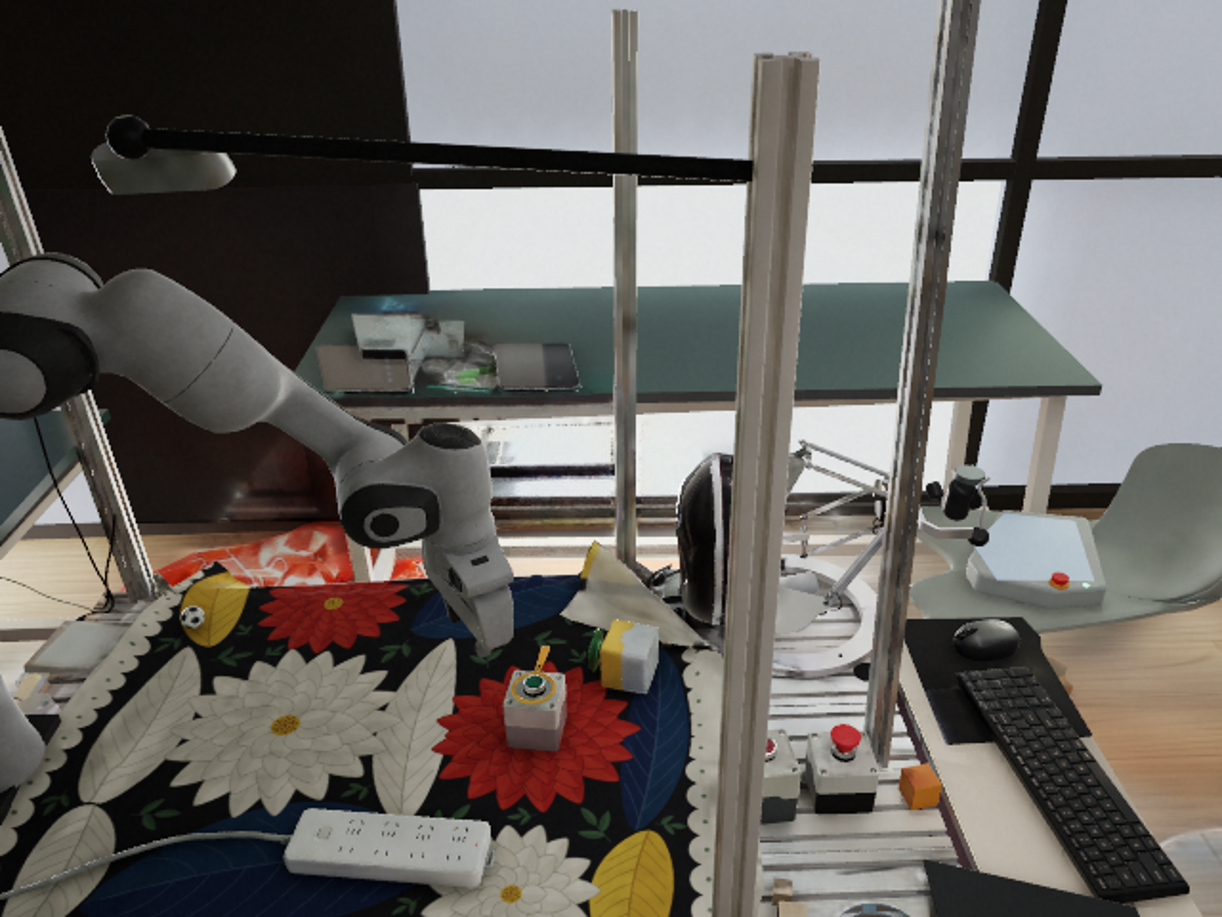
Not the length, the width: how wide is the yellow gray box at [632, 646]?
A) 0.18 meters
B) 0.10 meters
B) 0.10 meters
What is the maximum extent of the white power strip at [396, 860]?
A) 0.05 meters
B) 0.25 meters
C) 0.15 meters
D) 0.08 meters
B) 0.25 meters
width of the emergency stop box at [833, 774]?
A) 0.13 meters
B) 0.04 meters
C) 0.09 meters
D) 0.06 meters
C) 0.09 meters
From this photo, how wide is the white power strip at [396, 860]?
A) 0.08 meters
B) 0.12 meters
A) 0.08 meters
